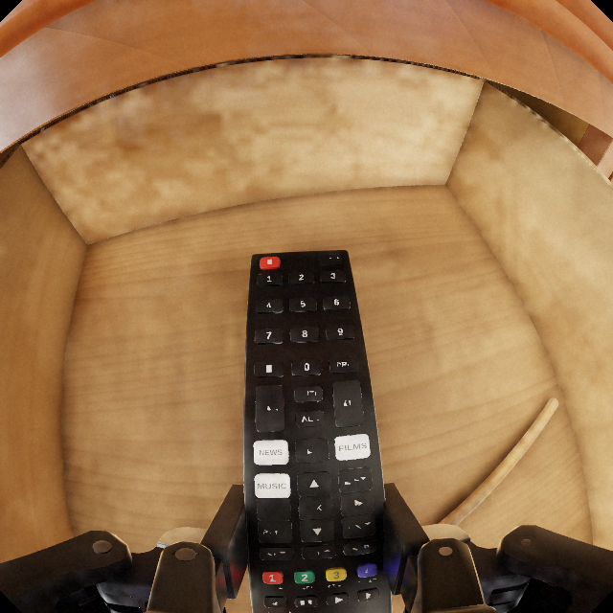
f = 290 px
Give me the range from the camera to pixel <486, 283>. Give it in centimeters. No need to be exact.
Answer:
The camera is 18 cm from pixel <486, 283>.
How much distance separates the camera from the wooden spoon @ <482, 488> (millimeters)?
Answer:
I'd estimate 106 mm.
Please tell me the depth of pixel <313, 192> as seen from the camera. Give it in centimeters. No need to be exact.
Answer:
Pixel <313, 192> sits about 21 cm away.
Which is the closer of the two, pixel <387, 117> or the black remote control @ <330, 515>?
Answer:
It looks like the black remote control @ <330, 515> is nearer.
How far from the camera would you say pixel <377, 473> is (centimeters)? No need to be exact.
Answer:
Depth: 7 cm.
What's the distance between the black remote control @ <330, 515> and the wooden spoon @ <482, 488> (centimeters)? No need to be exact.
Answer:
Straight line: 10 cm.
